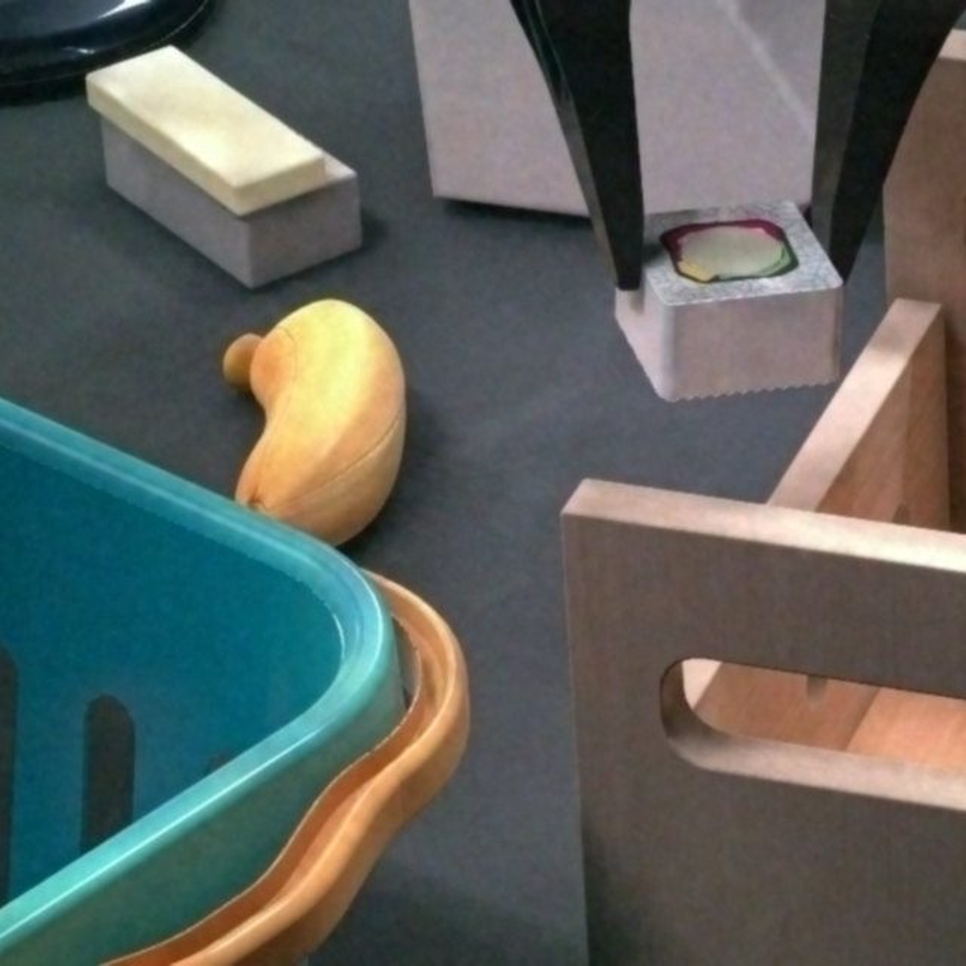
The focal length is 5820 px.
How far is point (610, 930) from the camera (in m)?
1.106
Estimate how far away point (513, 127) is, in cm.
142.5
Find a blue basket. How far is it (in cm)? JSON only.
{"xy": [79, 538], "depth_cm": 111.5}
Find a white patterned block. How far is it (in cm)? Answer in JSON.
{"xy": [746, 279], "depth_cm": 111.5}
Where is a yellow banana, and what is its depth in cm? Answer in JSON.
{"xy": [344, 372], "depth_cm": 132.2}
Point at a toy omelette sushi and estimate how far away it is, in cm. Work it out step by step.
Location: (189, 115)
Opposite edges: (174, 233), (261, 108)
Apparent size = √((261 - 174)² + (233 - 108)²) = 152 px
True size ≈ 3.9 cm
Distance = focal length × true size / apparent size = 5820 × 3.9 / 152 = 149.3 cm
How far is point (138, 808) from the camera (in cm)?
112.4
